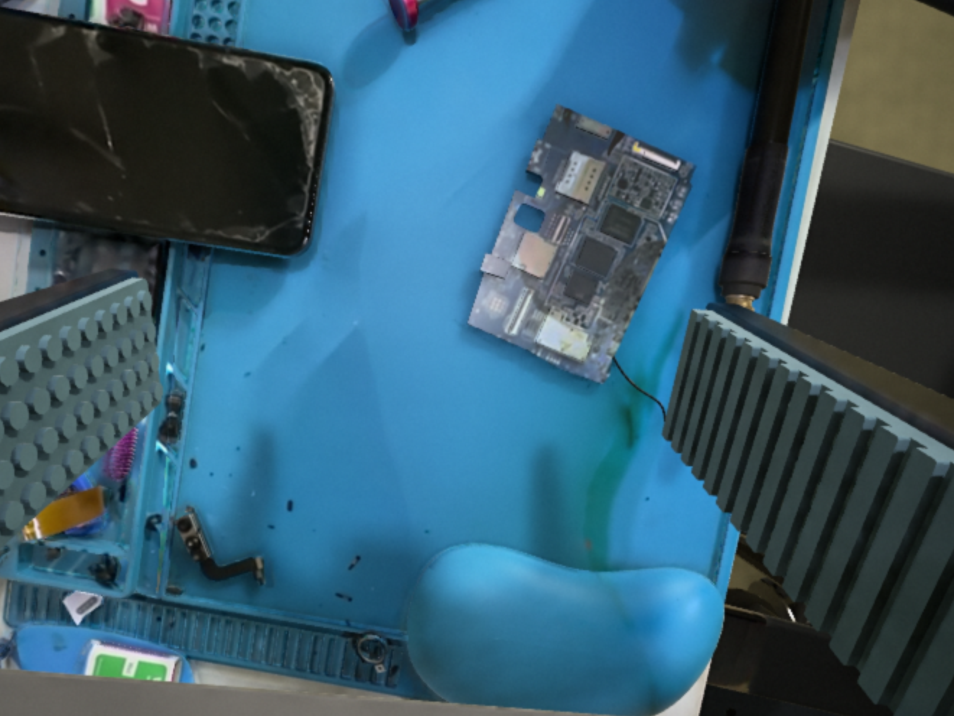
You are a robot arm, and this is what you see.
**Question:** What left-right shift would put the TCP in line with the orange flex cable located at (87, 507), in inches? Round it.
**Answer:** Probably 6 inches to the left.

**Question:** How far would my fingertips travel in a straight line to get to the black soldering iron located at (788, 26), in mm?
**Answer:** About 218 millimeters from the black soldering iron located at (788, 26).

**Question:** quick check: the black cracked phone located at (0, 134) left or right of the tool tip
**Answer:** Pretty sure it's left.

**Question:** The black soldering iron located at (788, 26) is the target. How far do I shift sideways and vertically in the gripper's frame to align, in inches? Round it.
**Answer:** In the gripper's frame, pointing the fingers straight at the black soldering iron located at (788, 26) calls for a shift of 5 inches to the right and 3 inches up.

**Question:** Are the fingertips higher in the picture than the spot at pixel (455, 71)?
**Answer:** Nope.

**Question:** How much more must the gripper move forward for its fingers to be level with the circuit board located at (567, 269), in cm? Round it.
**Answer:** Around 13 centimeters forward.

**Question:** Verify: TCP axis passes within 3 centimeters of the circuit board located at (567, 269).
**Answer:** nope

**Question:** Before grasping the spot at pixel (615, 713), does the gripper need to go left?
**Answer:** nope

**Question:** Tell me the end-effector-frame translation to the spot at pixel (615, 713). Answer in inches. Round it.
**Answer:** In the gripper frame, the offset from the fingertips to the spot at pixel (615, 713) is 3 inches to the right, 7 inches down and 3 inches forward.

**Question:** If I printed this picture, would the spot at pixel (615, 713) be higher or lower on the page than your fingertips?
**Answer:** The spot at pixel (615, 713) is lower in the picture.

